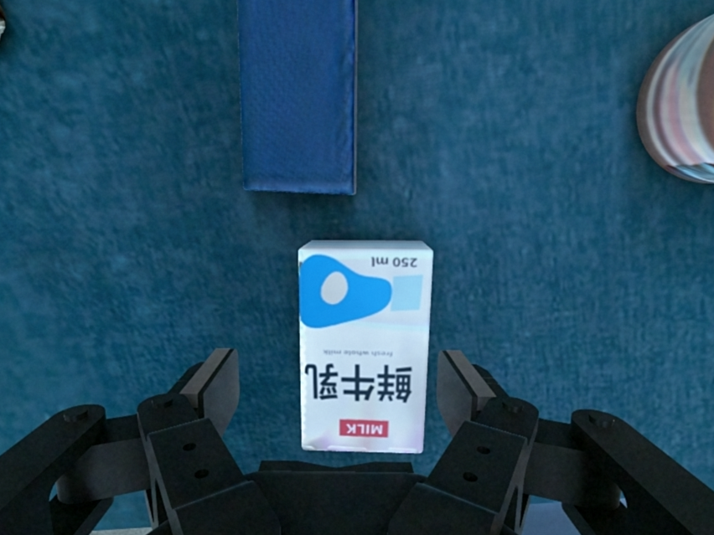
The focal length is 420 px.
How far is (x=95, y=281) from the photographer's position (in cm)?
24.6

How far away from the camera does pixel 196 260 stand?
9.51 inches

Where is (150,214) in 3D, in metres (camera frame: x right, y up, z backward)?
(-0.121, 0.031, -0.238)

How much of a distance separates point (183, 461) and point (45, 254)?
23.8cm

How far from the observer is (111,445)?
0.094m

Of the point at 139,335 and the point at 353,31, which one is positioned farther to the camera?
the point at 139,335

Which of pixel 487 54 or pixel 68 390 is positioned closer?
pixel 487 54

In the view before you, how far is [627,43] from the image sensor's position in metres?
0.215

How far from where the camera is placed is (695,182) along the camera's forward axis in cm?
22.5

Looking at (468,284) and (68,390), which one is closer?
(468,284)

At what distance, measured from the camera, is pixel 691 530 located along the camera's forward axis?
6.9 centimetres

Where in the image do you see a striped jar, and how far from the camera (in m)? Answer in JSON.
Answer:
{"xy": [676, 88], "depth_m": 0.193}

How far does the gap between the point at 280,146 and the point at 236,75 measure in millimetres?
64

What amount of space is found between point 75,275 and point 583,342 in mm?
303

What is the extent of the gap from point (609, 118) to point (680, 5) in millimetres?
59

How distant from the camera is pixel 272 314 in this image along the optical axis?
9.67 inches

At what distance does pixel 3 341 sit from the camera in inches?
10.04

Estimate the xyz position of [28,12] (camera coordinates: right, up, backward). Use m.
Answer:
(-0.182, 0.141, -0.221)
